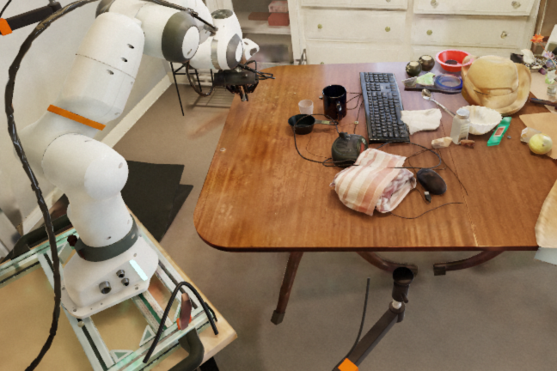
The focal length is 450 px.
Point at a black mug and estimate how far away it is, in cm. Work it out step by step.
Position in the image: (337, 106)
Endpoints: (333, 84), (335, 120)
Apparent size = sqrt((335 - 333)**2 + (120 - 84)**2) = 36 px
Physical size ~ 12.6 cm
Depth = focal length * physical size / apparent size = 450 * 12.6 / 36 = 157.5 cm
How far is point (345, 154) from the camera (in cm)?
135.4
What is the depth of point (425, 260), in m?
2.10
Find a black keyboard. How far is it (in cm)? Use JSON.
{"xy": [383, 125], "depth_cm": 149.0}
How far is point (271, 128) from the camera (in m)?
1.55
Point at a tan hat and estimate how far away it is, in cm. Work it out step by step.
Position in the image: (511, 82)
Endpoints: (461, 72), (528, 95)
Apparent size = sqrt((528 - 461)**2 + (95 - 72)**2) = 71 px
Physical size ~ 25.2 cm
Depth = focal length * physical size / apparent size = 450 * 25.2 / 71 = 159.7 cm
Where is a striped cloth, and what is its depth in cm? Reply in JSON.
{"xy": [354, 191], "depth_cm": 120.1}
